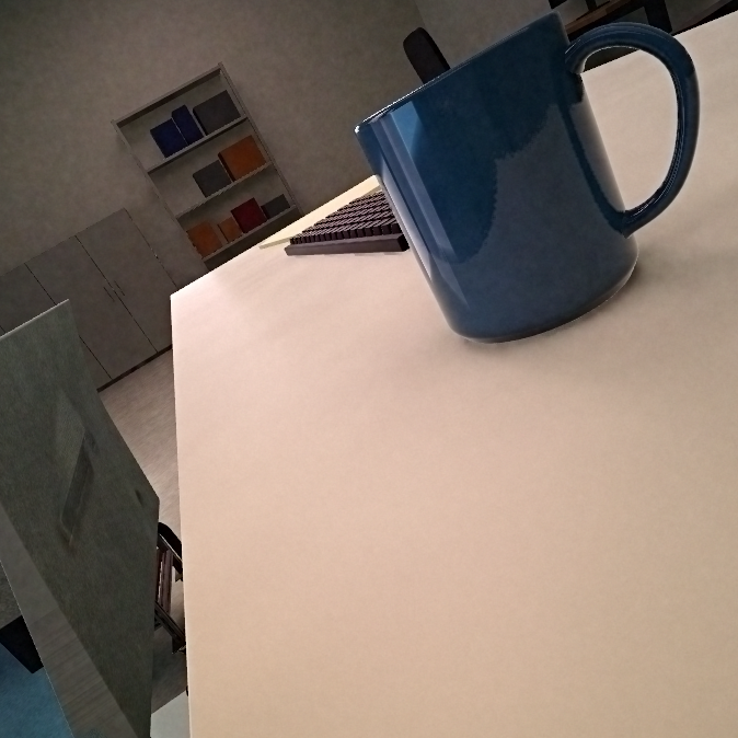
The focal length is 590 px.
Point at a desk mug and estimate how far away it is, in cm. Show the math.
Pixel: (484, 207)
Endpoints: (495, 42), (618, 289)
Size in pixels = sqrt((618 - 495)^2 + (289 - 42)^2) = 276 px
Real size: about 9.2 cm
Distance from the camera = focal length * real size / size in pixels = 590 * 9.2 / 276 = 19.7 cm
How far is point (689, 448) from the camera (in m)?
0.132
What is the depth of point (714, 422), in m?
0.135
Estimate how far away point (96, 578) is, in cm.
64.3
